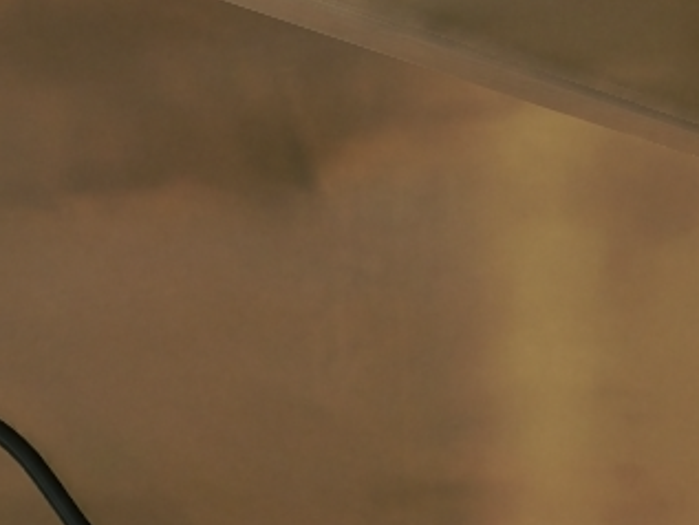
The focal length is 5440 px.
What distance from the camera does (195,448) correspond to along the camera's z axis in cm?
205.1

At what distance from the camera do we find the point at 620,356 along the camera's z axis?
1929mm

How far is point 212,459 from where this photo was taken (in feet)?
6.711

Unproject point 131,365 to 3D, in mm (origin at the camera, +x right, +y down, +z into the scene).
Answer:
(-83, 39, 2070)

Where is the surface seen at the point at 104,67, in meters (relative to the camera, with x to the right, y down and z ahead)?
(-0.093, -0.074, 2.078)

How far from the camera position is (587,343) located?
1.938 metres

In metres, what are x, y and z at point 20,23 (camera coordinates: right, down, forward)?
(-0.127, -0.092, 2.104)

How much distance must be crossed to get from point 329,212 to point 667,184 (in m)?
0.152

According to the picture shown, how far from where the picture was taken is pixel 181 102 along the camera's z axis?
80.88 inches

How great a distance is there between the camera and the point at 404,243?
1989 millimetres

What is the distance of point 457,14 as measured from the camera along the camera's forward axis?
1.135m

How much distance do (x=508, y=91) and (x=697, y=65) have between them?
4.5 cm

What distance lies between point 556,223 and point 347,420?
0.120 m

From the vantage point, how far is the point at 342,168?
2.007 metres

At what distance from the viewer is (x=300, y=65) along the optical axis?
6.623ft

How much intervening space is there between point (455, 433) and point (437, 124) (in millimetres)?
112
